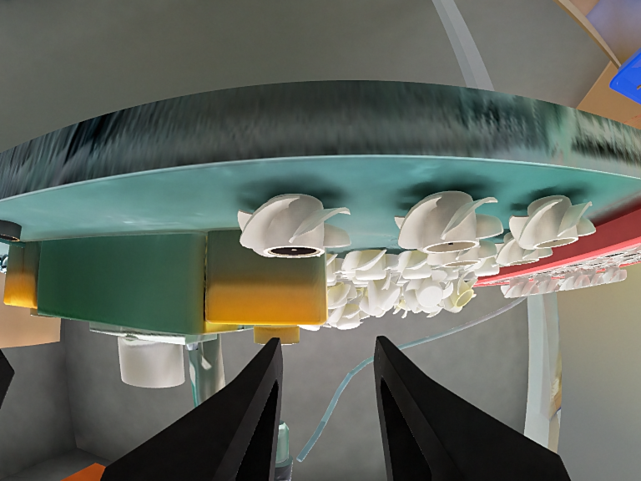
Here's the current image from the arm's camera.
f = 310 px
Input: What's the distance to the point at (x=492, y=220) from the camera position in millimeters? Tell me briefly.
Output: It's 112mm away.
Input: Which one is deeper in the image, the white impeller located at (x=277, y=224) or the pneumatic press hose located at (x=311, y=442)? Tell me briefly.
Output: The more distant is the pneumatic press hose.
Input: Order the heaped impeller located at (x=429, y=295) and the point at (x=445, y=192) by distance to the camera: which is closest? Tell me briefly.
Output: The point at (x=445, y=192), by the look of it.
